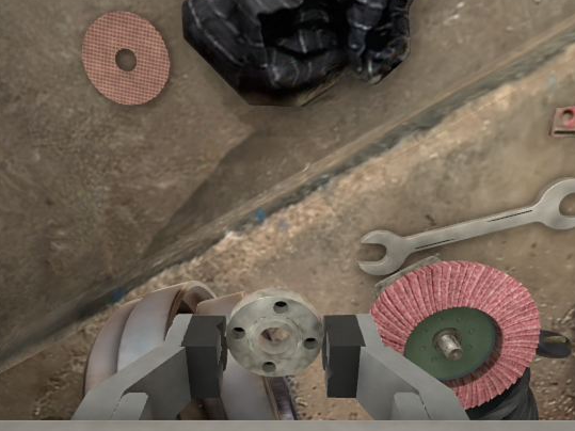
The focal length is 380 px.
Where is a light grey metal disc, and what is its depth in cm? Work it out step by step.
Location: (256, 320)
Opposite edges: (226, 332), (322, 332)
Span in the image = 322 - 226 = 96 px
True span ≈ 2.9 cm
Distance = focal length * true span / span in the image = 380 * 2.9 / 96 = 11.5 cm
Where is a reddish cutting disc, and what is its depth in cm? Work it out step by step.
Location: (112, 27)
Opposite edges: (82, 58), (169, 58)
Span in the image = 169 - 82 = 87 px
True span ≈ 6.4 cm
Distance = focal length * true span / span in the image = 380 * 6.4 / 87 = 28.0 cm
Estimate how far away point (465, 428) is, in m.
0.066
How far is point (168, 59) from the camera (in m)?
0.281
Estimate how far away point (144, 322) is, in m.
0.200
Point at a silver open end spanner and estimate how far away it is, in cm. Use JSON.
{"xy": [554, 195], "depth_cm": 26.8}
